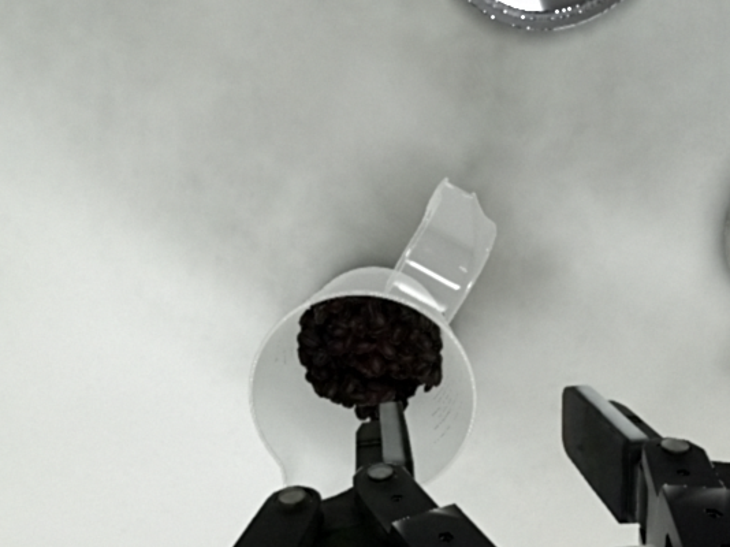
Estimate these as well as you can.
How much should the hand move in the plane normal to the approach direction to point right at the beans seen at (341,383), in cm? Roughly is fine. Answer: left 4 centimetres; down 2 centimetres
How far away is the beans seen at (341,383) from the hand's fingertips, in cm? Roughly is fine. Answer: ~10 centimetres
